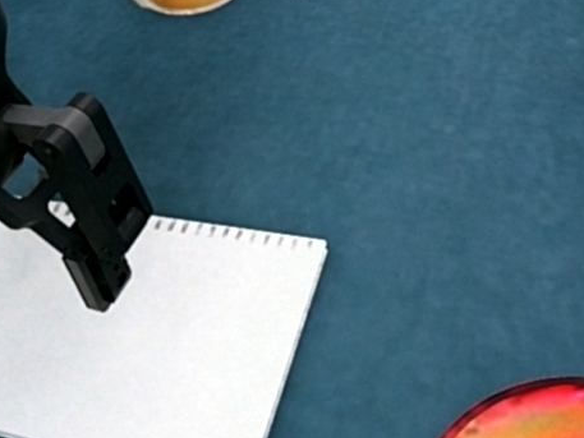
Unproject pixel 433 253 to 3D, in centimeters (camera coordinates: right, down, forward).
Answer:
(8.2, 2.0, 43.2)

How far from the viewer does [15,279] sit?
17.26 inches

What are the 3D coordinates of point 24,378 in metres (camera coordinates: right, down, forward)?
(-0.135, 0.081, 0.394)

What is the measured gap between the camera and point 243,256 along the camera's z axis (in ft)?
1.421

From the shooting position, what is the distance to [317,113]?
1.713 feet

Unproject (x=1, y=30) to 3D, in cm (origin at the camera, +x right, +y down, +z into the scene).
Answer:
(-9.4, -6.2, 25.3)

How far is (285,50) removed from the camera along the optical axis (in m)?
0.573

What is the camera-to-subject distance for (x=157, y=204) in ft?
1.570

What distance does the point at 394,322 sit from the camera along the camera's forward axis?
404 millimetres

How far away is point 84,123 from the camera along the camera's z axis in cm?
24.9

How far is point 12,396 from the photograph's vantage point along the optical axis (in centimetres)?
38.8

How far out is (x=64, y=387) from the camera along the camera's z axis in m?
0.388
